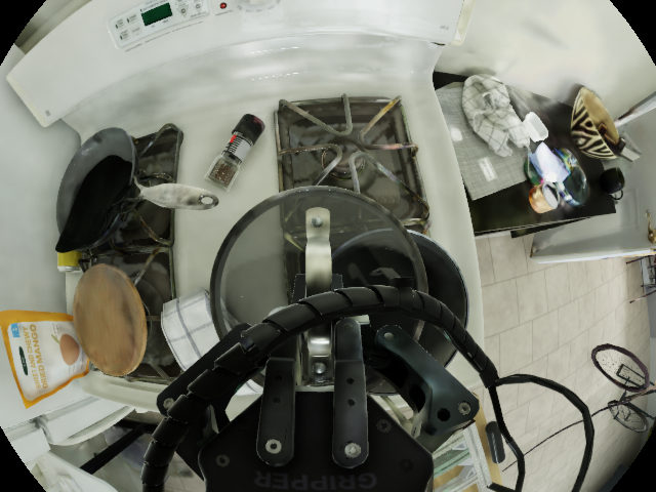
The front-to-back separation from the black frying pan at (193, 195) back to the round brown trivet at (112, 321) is 1.5 inches.
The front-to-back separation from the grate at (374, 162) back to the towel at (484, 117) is 8.7 inches.
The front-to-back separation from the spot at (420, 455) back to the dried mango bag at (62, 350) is 6.7 inches.
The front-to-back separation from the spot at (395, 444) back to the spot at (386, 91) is 13.0 inches.
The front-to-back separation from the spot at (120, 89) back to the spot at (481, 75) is 10.7 inches.
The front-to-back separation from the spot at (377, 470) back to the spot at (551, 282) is 48.5 inches.
